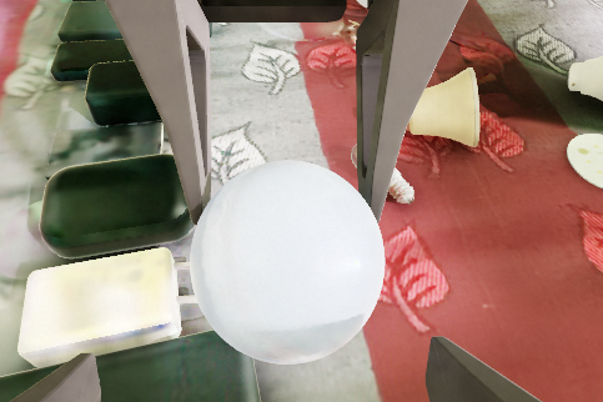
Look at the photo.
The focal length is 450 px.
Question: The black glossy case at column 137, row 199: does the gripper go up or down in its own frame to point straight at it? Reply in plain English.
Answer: Move down.

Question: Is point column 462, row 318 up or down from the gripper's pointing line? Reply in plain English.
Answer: For pointing at point column 462, row 318, the required vertical shift in gripper coordinates is down.

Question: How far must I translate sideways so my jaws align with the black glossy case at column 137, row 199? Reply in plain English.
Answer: Best guess: 75 millimetres to the left.

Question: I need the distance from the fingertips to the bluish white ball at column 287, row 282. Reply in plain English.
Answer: About 20 millimetres.

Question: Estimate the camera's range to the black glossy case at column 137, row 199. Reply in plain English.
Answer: That's 262 millimetres.

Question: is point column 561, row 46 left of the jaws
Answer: no

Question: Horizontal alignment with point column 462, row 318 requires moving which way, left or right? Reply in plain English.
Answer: Point column 462, row 318? right.

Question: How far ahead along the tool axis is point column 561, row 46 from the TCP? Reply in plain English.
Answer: 336 millimetres from the fingertips.

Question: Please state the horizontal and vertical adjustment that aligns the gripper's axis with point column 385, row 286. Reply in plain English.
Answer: The gripper should go 67 millimetres to the right and 77 millimetres down.

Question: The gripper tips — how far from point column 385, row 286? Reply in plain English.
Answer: 171 millimetres from the fingertips.

